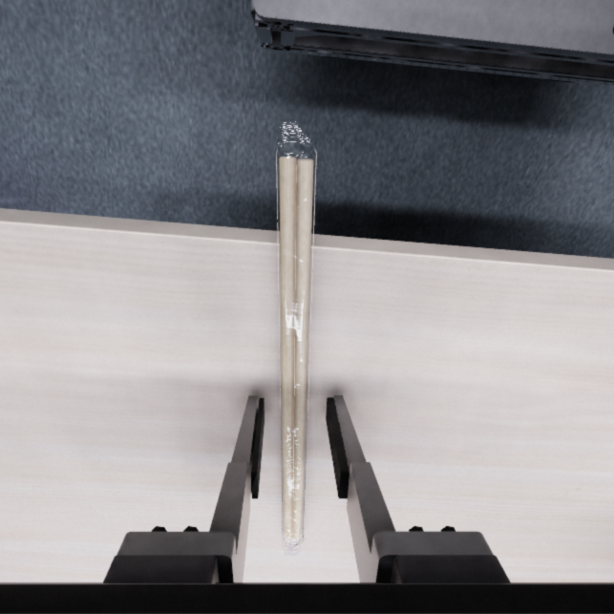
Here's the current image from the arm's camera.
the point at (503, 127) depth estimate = 65.7 cm
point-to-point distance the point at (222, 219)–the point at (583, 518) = 63.6 cm
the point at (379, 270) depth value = 14.0 cm
